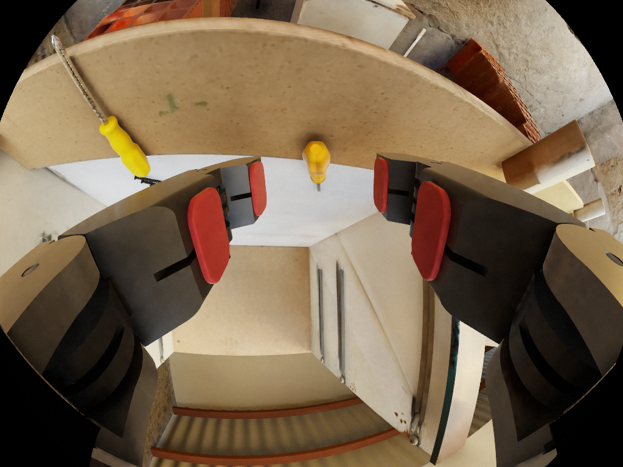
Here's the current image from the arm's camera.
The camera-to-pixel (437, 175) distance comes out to 7.2 cm.
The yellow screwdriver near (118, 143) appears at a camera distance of 13.3 cm.
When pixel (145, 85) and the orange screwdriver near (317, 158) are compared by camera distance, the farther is the orange screwdriver near (317, 158).
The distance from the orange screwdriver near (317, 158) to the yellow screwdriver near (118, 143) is 17.4 cm.
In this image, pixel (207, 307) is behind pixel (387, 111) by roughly 71.5 cm.
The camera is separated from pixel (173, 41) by 7.8 cm.
